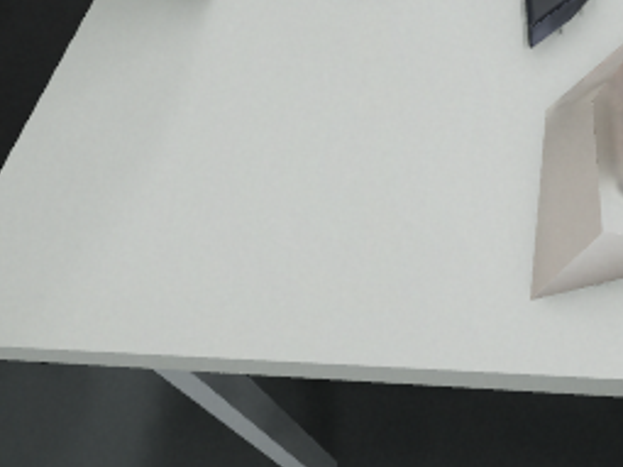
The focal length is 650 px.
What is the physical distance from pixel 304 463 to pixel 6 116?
664 millimetres

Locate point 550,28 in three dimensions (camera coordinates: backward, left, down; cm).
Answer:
(-41.6, -15.9, -13.8)

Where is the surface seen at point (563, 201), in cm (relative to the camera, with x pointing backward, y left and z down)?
(-34.6, -13.3, -1.9)

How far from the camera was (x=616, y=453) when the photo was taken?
96.7cm

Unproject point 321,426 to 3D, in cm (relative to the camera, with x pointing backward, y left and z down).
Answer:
(-111.0, -1.7, 30.0)

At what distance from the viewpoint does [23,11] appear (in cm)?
113.7

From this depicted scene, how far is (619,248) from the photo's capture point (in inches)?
12.59

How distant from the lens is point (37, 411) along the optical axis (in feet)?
4.21

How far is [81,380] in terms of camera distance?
128.8 centimetres

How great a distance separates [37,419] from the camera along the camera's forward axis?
1.27 metres

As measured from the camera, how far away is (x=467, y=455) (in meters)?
1.02

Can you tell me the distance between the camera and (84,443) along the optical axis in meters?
1.22

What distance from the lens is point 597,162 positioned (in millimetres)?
334
